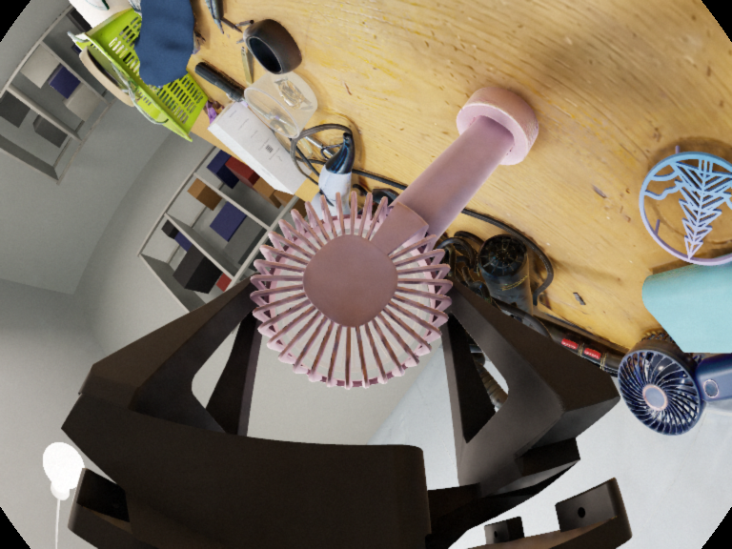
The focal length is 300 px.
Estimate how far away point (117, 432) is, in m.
0.035
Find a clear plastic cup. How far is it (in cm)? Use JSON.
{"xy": [290, 92], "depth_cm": 21.2}
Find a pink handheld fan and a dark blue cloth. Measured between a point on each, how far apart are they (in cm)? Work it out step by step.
Pink handheld fan: at (364, 270), depth ≈ 9.3 cm
Dark blue cloth: at (174, 27), depth ≈ 16.7 cm
Difference across the image ≈ 28.8 cm
Depth difference = 16.7 − 9.3 = 7.4 cm
Distance = √(difference across the image² + depth difference²) = √(28.8² + 7.4²) = 29.7 cm
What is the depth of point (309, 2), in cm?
12.8
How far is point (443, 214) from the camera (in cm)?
11.0
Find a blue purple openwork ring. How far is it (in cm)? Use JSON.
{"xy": [699, 225], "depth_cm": 7.5}
